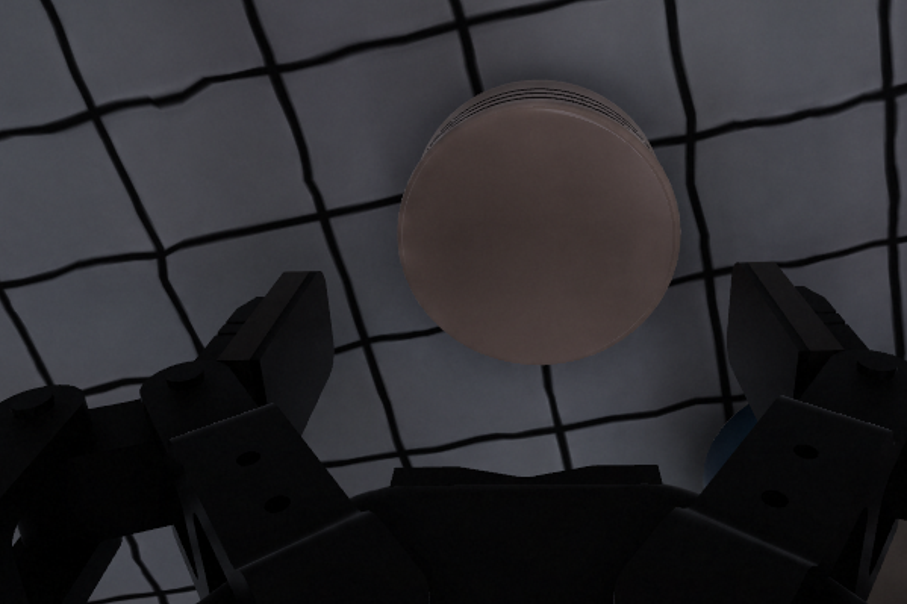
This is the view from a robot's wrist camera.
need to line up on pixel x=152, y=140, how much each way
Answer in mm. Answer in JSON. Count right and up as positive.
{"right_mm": -94, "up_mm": 22}

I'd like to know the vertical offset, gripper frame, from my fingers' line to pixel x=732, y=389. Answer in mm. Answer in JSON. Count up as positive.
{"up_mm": -47}

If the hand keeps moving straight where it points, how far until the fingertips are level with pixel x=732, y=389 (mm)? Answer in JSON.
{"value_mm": 44}

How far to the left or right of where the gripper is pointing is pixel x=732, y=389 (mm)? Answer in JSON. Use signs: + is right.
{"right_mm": 57}

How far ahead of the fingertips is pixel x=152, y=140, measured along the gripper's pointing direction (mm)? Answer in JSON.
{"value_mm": 46}

